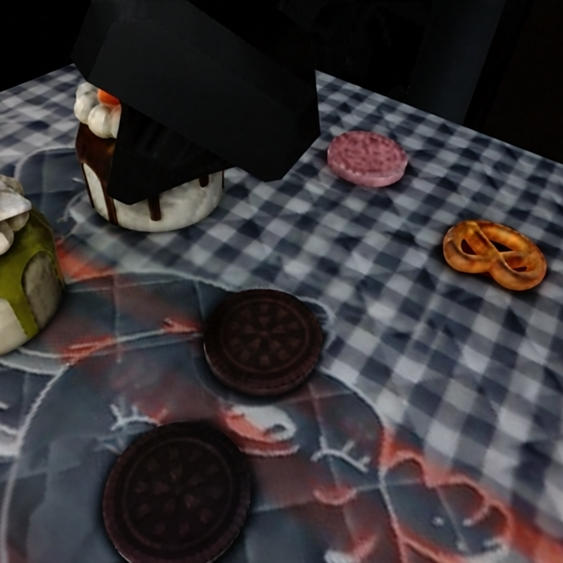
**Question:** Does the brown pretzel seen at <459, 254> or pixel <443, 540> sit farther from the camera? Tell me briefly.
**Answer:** The brown pretzel seen at <459, 254> is deeper.

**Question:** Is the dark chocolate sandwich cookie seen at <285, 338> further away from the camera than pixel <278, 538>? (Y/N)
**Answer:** Y

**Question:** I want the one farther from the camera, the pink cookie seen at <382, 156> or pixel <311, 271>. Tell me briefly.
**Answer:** The pink cookie seen at <382, 156> lies farther out.

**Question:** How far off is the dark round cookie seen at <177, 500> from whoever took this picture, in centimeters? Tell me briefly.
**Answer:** That's 15.1 centimeters.

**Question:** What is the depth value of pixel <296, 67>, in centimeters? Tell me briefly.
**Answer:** Depth: 12.4 centimeters.

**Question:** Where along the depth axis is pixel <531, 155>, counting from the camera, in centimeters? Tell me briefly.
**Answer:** Roughly 30.6 centimeters from the viewpoint.

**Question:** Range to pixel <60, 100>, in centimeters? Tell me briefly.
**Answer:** I'd say 30.2 centimeters.

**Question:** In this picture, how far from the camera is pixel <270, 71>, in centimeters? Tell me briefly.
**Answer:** I'd estimate 11.8 centimeters.

